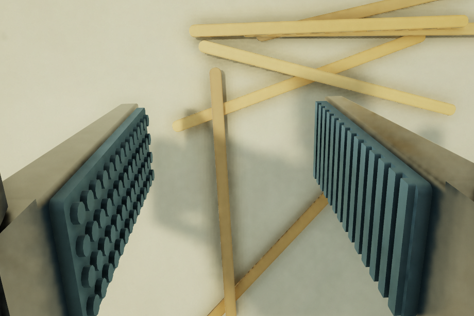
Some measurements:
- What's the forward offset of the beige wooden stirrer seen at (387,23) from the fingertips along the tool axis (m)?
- 0.06 m
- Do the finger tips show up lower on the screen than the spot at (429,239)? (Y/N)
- N
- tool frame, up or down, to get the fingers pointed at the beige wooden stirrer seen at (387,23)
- Up
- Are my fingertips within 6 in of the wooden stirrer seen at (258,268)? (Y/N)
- Y
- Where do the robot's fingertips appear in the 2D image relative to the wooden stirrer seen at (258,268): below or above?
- Above
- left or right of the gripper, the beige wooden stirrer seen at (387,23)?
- Right
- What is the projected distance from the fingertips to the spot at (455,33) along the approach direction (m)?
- 0.06 m
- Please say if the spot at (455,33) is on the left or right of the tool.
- Right
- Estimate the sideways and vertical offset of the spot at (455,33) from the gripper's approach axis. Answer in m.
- 0.09 m to the right, then 0.03 m up
